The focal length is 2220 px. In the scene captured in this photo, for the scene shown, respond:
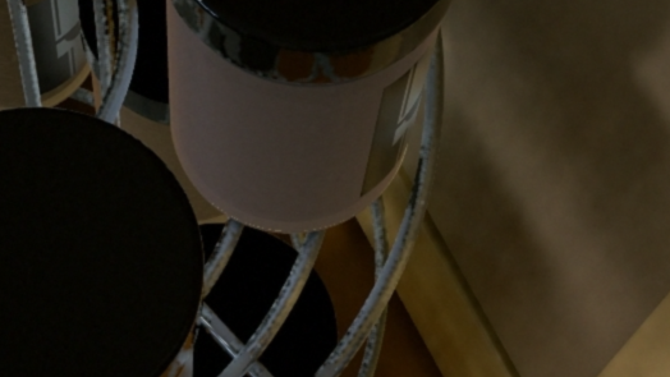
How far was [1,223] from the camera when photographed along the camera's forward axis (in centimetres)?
29.3

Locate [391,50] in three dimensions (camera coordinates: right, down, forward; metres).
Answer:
(0.008, -0.019, 0.312)

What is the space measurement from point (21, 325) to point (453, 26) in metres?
0.167

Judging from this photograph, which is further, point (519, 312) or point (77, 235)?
point (519, 312)

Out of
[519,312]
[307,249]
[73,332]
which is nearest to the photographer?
[73,332]

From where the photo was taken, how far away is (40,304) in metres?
0.290

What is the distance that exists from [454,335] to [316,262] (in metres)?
0.047

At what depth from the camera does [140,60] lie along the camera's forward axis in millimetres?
440

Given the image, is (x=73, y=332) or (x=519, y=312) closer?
(x=73, y=332)

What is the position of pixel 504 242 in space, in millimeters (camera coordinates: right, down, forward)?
(35, 11, 459)

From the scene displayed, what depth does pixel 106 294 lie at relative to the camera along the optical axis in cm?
29.1

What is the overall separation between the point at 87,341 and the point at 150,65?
0.516 ft

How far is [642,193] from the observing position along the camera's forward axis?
385 millimetres

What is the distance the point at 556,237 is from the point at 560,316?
23 millimetres

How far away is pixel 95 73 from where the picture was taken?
1.476 feet

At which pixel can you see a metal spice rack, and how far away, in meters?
(367,315), 0.357 meters

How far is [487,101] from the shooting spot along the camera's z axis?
1.425ft

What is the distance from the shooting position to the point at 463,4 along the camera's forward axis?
1.394 feet
